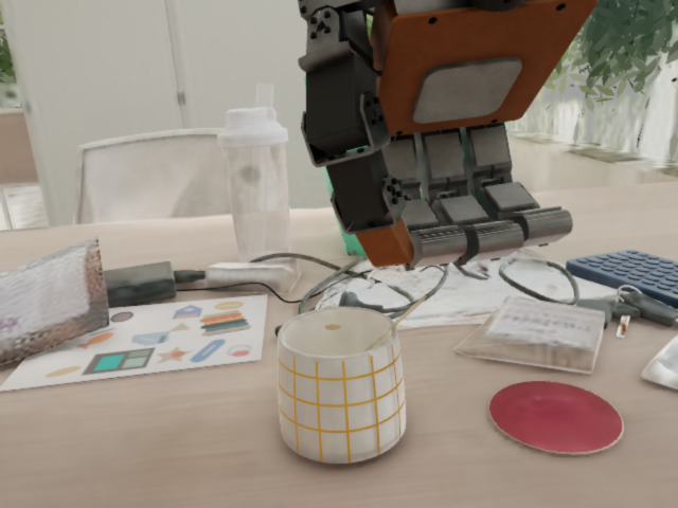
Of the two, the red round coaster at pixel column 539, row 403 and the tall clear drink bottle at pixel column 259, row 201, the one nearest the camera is the red round coaster.
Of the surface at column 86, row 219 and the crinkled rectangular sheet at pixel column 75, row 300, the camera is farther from the surface at column 86, row 219.
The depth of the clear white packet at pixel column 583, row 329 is 19.2 inches.
